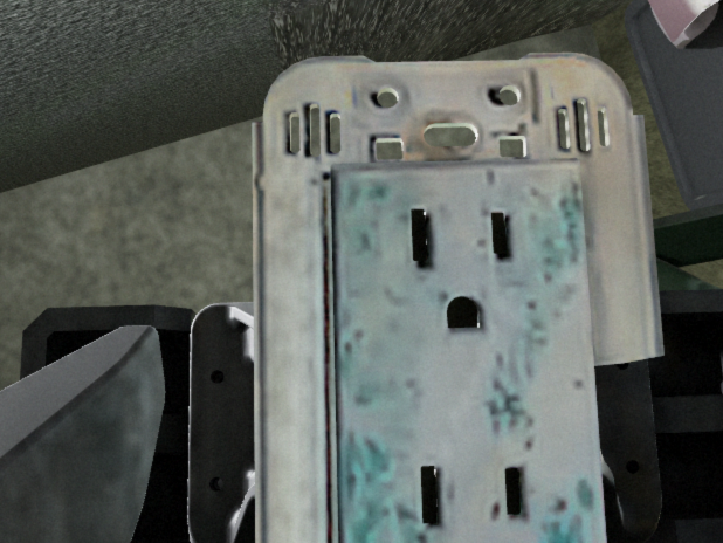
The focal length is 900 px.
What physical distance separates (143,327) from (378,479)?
0.05 m

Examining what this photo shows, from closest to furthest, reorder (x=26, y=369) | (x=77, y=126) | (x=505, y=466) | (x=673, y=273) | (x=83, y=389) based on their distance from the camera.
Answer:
1. (x=83, y=389)
2. (x=505, y=466)
3. (x=26, y=369)
4. (x=673, y=273)
5. (x=77, y=126)

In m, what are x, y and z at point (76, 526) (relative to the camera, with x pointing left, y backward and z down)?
(0.027, -0.087, 0.024)

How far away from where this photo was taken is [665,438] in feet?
0.78

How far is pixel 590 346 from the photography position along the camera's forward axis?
13.7 centimetres

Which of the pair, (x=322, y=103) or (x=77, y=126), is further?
(x=77, y=126)

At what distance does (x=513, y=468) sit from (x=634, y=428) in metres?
0.09

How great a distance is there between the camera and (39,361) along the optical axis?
21.9 centimetres

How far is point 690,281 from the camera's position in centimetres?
81.9

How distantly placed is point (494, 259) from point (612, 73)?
0.04 metres

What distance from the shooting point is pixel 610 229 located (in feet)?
0.47

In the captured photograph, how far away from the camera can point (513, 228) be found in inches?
5.50

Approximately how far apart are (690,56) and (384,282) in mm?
1502

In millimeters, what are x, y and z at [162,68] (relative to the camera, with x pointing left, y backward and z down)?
(300, -1352, -306)

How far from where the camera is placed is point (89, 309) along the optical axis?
22.2 cm

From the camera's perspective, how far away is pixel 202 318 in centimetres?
21.3

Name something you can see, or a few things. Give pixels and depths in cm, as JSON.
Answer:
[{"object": "outlet", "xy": [439, 370], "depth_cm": 13.7}]

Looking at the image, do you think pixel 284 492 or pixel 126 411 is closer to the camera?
pixel 126 411
